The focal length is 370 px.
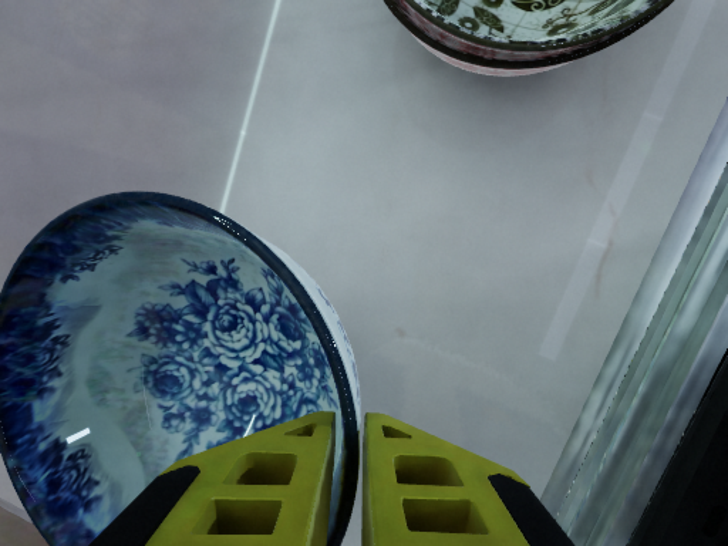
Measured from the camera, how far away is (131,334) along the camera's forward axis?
13.8 centimetres

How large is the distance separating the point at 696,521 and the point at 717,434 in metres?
0.04

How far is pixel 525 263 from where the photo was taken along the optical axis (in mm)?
186

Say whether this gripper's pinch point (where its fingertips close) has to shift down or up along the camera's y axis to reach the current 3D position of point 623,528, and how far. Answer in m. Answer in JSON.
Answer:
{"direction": "down", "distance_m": 0.090}

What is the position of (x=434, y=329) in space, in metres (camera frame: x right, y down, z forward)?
(0.038, 0.030, 0.198)

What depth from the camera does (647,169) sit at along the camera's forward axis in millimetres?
172

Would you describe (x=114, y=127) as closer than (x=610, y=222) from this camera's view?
No

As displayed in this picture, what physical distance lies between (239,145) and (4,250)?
0.598ft

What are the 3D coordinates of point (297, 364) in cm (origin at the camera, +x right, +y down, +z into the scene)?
(-2.4, 3.3, 13.3)

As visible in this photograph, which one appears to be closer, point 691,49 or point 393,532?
point 393,532

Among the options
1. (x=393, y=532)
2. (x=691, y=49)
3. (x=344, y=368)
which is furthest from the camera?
(x=691, y=49)

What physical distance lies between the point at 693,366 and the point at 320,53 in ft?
0.78

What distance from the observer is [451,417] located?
20.1 centimetres

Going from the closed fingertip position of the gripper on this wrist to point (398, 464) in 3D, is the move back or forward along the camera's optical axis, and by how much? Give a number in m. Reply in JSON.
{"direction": "back", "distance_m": 0.025}

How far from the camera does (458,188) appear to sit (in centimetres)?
18.9

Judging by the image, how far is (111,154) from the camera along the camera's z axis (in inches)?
8.82

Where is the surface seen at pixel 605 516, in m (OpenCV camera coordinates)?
(0.126, 0.127, 0.193)

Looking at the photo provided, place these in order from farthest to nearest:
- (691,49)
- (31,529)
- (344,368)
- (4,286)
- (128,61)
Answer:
(31,529)
(128,61)
(691,49)
(4,286)
(344,368)

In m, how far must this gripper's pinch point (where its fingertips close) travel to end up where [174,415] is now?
0.09

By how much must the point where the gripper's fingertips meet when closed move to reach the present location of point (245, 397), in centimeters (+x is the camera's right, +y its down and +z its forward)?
(-4.2, 1.0, 4.8)

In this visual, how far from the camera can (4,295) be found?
10.6 cm

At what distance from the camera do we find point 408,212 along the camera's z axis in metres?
0.19

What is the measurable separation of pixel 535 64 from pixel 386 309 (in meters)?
0.13

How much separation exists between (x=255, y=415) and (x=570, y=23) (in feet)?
0.62

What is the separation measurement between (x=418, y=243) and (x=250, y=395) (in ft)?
0.36

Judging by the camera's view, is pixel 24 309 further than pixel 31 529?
No

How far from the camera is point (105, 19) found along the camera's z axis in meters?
0.22
